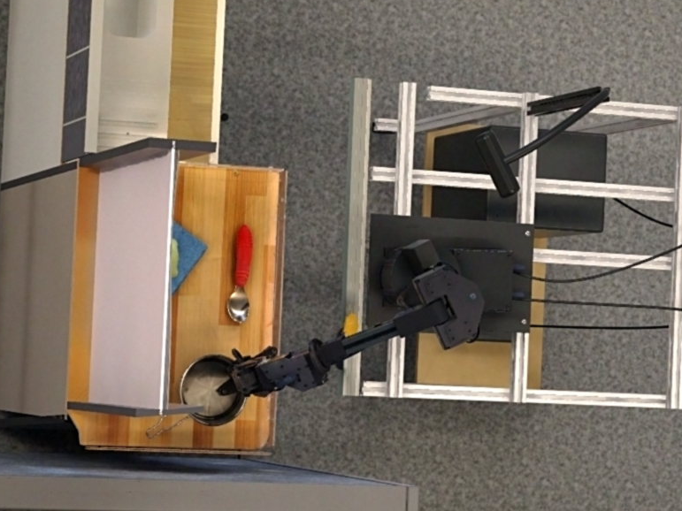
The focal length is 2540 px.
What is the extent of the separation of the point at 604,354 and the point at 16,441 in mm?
1046

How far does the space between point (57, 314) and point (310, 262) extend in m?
0.742

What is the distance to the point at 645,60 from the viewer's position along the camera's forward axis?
4483 millimetres

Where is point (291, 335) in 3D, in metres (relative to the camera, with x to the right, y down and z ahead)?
(-0.083, 0.134, 4.267)

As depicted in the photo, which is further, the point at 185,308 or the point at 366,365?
the point at 366,365

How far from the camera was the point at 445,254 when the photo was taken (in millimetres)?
3616

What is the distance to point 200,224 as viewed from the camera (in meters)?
3.604

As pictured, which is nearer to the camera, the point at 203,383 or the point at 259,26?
the point at 203,383

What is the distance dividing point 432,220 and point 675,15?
99.6 centimetres

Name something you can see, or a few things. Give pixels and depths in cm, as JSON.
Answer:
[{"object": "spoon", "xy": [241, 300], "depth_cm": 361.7}]

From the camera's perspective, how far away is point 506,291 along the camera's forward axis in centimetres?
368.3

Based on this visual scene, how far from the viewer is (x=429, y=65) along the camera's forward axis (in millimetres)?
4357

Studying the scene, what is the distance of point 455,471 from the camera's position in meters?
4.350

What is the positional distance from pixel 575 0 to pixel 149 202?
1.401 metres

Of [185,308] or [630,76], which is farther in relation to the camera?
[630,76]

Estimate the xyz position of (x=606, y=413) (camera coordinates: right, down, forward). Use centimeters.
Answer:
(46.6, 27.7, 444.0)

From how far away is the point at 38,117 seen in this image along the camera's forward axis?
3852mm

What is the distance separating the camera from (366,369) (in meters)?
4.306
